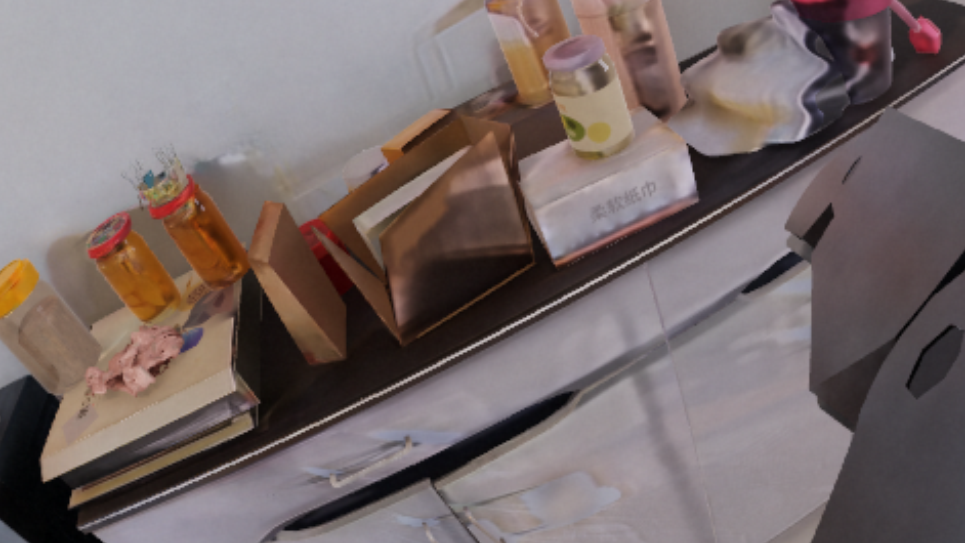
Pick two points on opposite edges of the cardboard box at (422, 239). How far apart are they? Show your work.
Actual span ≈ 21.6 cm
Endpoints: (354, 285), (520, 175)
Span in pixels = sqrt((520 - 354)^2 + (285 - 175)^2) = 199 px
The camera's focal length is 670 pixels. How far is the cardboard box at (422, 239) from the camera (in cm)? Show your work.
Distance = focal length * actual span / span in pixels = 670 * 21.6 / 199 = 72.7 cm
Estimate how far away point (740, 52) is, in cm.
76.1
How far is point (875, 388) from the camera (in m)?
0.036
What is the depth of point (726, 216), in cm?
71.5
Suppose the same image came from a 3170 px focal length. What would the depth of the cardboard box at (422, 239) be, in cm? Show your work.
Distance = focal length * actual span / span in pixels = 3170 * 21.6 / 199 = 344.1 cm
